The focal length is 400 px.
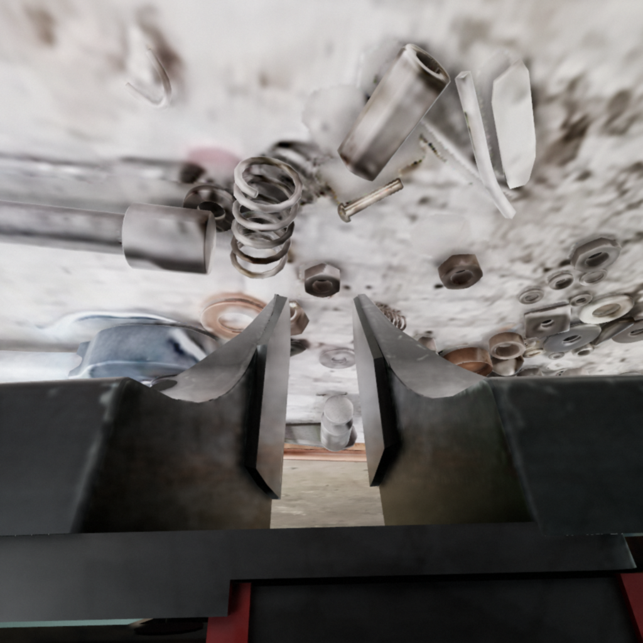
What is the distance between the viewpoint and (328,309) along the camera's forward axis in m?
0.173

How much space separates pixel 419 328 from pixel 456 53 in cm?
11.7

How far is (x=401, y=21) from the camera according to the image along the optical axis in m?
0.085

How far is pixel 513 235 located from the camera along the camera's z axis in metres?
0.138

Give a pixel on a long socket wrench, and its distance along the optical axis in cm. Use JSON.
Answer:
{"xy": [180, 253], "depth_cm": 11.1}

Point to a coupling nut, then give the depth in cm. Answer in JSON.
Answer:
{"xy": [380, 116], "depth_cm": 9.0}

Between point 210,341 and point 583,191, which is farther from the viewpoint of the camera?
point 210,341

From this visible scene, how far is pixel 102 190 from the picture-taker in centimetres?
12.0

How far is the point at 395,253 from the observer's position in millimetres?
145

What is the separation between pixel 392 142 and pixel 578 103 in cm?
5.0

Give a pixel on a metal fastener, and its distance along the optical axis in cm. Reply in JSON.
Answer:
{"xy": [388, 189], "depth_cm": 11.6}

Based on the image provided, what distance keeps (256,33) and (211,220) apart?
4.9 cm

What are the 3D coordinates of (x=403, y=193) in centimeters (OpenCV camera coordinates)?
(2.5, -3.9, 12.2)

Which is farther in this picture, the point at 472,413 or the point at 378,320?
the point at 378,320

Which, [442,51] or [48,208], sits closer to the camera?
[442,51]

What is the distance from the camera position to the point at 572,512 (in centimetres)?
2.8

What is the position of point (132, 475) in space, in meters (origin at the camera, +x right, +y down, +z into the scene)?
(-0.017, 0.014, 0.036)

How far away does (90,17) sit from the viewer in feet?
0.275

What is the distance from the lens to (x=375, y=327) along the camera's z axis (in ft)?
0.351

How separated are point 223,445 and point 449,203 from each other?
10.1 cm

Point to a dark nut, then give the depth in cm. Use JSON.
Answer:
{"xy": [317, 290], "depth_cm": 15.2}
